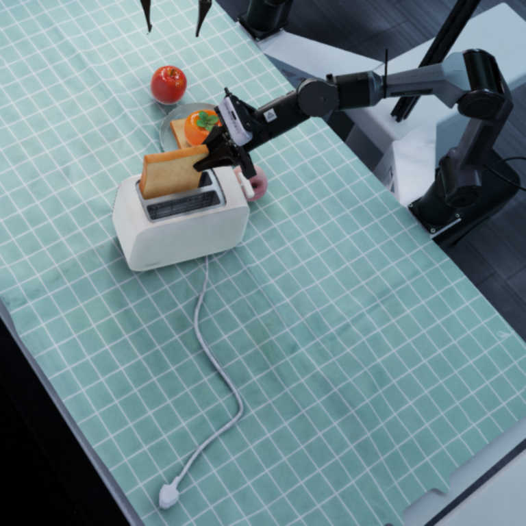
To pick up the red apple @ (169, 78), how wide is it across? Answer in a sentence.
The real width of the red apple @ (169, 78) is roughly 0.08 m.
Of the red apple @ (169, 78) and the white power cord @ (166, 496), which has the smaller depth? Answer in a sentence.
In the depth comparison of the red apple @ (169, 78) and the white power cord @ (166, 496), the closer one is the white power cord.
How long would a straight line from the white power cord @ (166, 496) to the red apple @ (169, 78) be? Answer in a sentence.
Measured in 3D, the distance from the white power cord @ (166, 496) to the red apple @ (169, 78) is 0.83 m.
